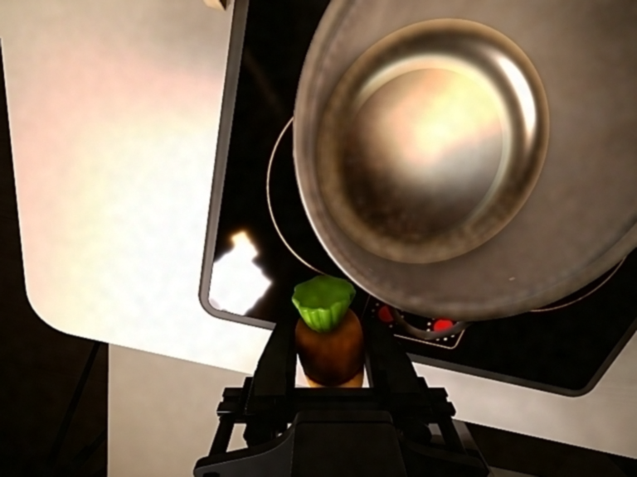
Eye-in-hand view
Operator: what is distance of pixel (297, 278) to the camera
Answer in millimetres. Format: JSON
Robot: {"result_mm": 136}
Operator: Estimate the distance between the camera and the toy carrot @ (326, 306). Answer in millimetres. Format: JSON
Robot: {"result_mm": 100}
Operator: Quick one: depth of pixel (389, 278), in millimetres? Format: JSON
Robot: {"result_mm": 94}
Operator: Please give distance of the toy carrot @ (326, 306) from pixel (240, 74). Answer in millimetres. Format: JSON
Robot: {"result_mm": 119}
Operator: Depth estimate for pixel (240, 74), please. Answer in millimetres. Format: JSON
Robot: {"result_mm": 108}
Operator: how much further is pixel (180, 399) than pixel (271, 81) from the cam
Answer in millimetres. Format: JSON
Robot: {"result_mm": 220}
Operator: Ranking pixel (25, 295) and pixel (177, 164) by distance from the camera, which comes out farther? Format: JSON
Robot: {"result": "pixel (25, 295)"}
